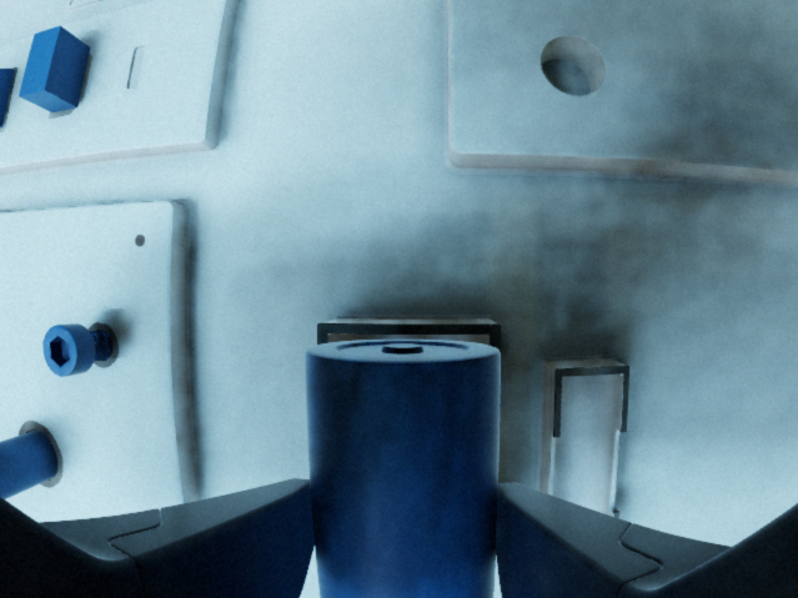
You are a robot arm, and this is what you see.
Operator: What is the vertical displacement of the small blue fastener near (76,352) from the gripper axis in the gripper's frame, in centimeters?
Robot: 2.5 cm up
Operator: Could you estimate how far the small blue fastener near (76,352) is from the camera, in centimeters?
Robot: 9.5 cm
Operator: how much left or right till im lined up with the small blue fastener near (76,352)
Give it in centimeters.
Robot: 7.9 cm to the left
